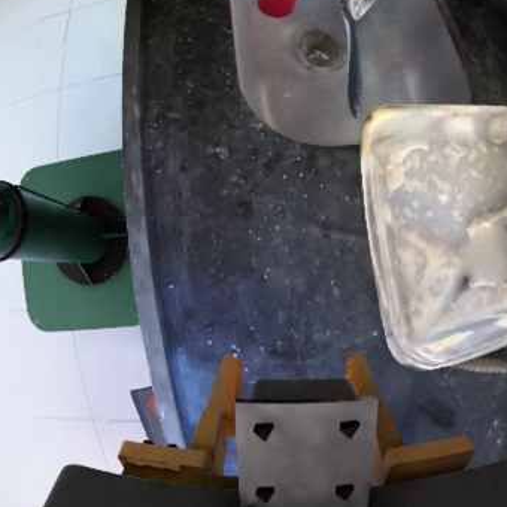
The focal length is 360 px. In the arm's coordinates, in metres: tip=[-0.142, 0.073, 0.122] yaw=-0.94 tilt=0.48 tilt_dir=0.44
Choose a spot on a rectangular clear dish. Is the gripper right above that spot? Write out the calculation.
Rectangular clear dish: pixel (430, 215)
Where the gripper would land: (271, 318)
Gap right in the picture ≈ 0.141 m
Gap up in the picture ≈ 0.088 m
Picture right, in the arm's axes = (cos(yaw), sin(yaw)) = (cos(-0.94), sin(-0.94)) = (0.590, -0.808)
Picture up, in the arm's axes = (-sin(yaw), cos(yaw)) = (0.808, 0.590)
Move = gap right × picture right + gap up × picture up = 0.141 × (0.590, -0.808) + 0.088 × (0.808, 0.590) = (0.154, -0.062) m
New position = tip + move = (-0.142, 0.073) + (0.154, -0.062) = (0.012, 0.011) m
Length of the move = √(0.154² + (-0.062)²) = 0.166 m
Lined up (within 0.02 m)? 0.166 ≥ 0.02, so no
